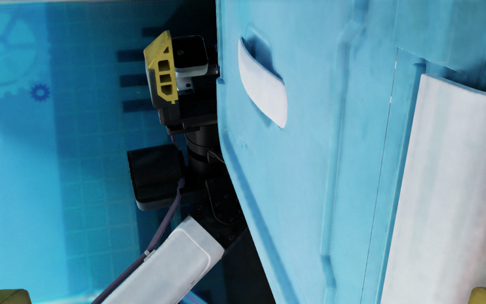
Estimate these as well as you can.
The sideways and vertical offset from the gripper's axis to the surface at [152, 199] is 104 mm left and 193 mm down.
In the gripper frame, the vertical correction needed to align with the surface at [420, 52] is 52 mm up.
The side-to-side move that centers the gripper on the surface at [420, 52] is 36 mm right.
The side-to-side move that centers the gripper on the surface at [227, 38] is 13 mm left.
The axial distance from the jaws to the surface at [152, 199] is 348 mm.
